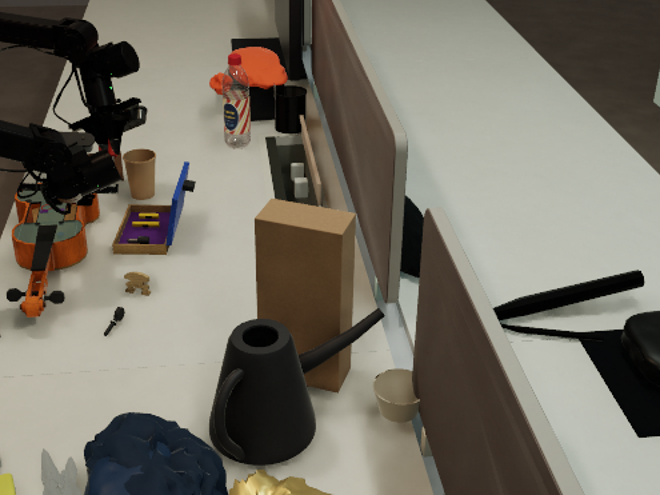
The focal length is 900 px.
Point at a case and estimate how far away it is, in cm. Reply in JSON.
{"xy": [167, 214], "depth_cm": 189.8}
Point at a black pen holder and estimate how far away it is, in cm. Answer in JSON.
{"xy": [290, 114], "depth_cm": 225.7}
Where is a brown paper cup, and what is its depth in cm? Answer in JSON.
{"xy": [140, 163], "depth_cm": 190.9}
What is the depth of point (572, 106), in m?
2.50
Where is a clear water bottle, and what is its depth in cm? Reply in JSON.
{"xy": [235, 131], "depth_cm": 217.1}
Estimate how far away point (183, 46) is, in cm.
287.4
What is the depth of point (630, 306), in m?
1.65
